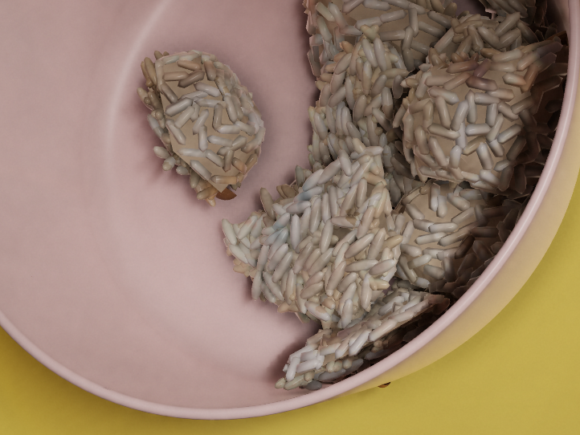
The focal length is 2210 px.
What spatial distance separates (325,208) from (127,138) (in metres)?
0.054

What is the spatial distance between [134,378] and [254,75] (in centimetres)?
7.1

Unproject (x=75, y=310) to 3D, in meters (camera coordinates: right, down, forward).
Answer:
(-0.038, 0.017, 0.394)

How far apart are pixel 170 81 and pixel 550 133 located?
0.072 metres

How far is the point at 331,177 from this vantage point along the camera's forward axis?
0.390 m

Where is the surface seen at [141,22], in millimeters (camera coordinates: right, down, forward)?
(-29, -38, 427)

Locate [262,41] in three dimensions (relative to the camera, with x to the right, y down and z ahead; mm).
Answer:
(-5, -33, 419)

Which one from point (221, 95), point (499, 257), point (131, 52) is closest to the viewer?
point (499, 257)

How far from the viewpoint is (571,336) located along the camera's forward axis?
387 mm

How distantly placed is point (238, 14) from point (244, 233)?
4.6 cm

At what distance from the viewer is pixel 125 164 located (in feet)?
1.391

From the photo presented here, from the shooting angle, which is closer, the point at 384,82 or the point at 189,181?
the point at 384,82

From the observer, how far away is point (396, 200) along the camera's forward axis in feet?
1.300

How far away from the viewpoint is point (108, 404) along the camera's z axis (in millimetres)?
418

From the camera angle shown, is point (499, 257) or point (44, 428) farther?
point (44, 428)

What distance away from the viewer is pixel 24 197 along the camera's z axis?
1.326 feet

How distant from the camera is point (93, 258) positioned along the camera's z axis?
16.22 inches

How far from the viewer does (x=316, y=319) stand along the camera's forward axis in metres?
0.390

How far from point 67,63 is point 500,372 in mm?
101

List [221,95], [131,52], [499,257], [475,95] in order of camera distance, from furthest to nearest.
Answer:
1. [131,52]
2. [221,95]
3. [475,95]
4. [499,257]

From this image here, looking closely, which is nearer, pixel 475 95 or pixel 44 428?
pixel 475 95

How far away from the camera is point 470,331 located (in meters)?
0.374

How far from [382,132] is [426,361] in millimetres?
46
